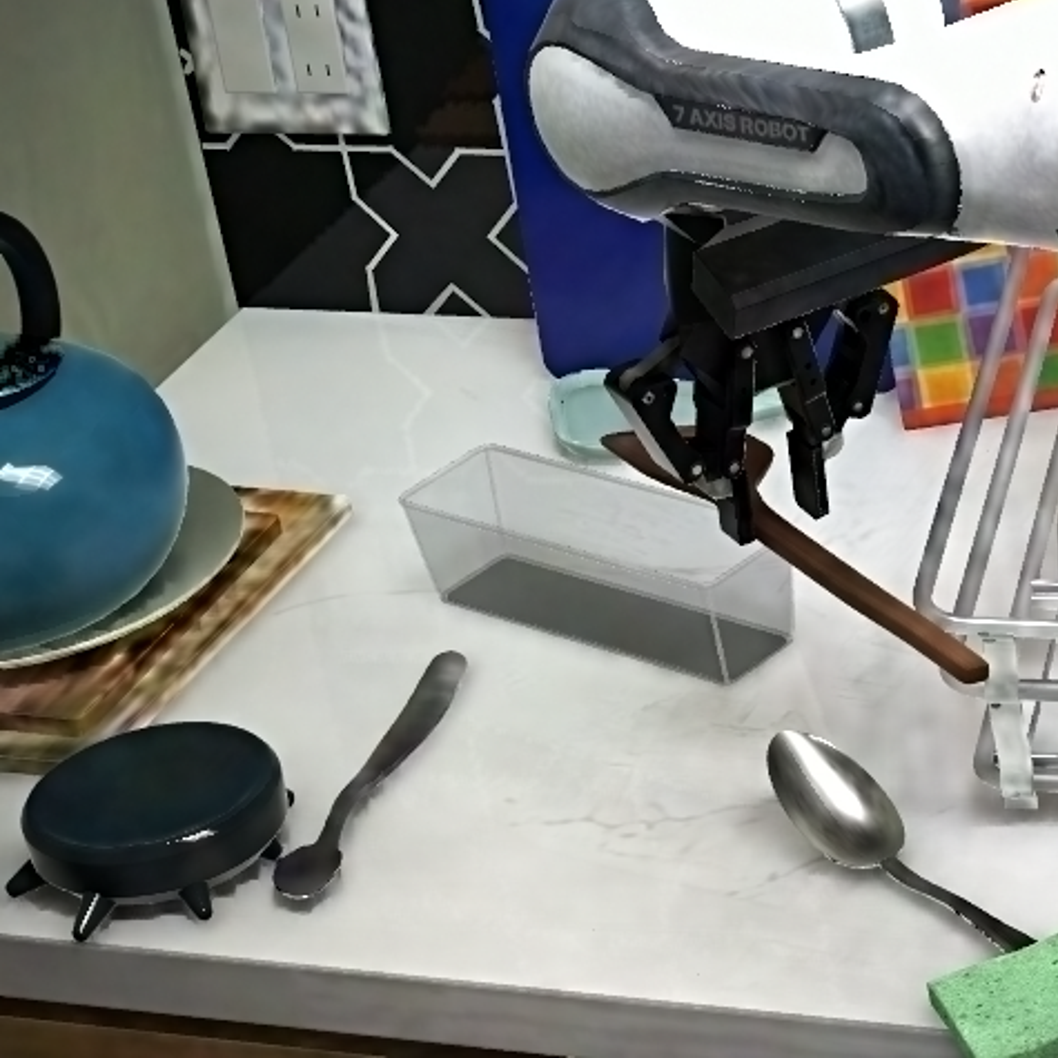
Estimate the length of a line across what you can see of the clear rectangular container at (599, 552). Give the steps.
Real span ≈ 8.7 cm
Opposite edges: (574, 640), (622, 479)
Span in pixels = √((622 − 574)² + (640 − 479)²) = 168 px
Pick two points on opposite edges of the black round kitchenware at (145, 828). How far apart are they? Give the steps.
Real span ≈ 12.8 cm
Opposite edges: (27, 850), (293, 801)
Span in pixels = √((293 − 27)² + (850 − 801)²) = 270 px
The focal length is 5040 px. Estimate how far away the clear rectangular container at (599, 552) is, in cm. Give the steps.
Distance = focal length × real span ÷ span in pixels = 5040 × 8.7 ÷ 168 = 261.0 cm
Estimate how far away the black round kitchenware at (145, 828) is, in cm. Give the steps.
Distance = focal length × real span ÷ span in pixels = 5040 × 12.8 ÷ 270 = 238.9 cm
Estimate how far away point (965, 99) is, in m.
1.859
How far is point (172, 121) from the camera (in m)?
2.926
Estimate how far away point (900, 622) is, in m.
2.153
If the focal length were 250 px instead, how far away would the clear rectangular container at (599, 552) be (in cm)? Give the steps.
Distance = focal length × real span ÷ span in pixels = 250 × 8.7 ÷ 168 = 12.9 cm
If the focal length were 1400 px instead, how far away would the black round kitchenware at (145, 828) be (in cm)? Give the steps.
Distance = focal length × real span ÷ span in pixels = 1400 × 12.8 ÷ 270 = 66.4 cm
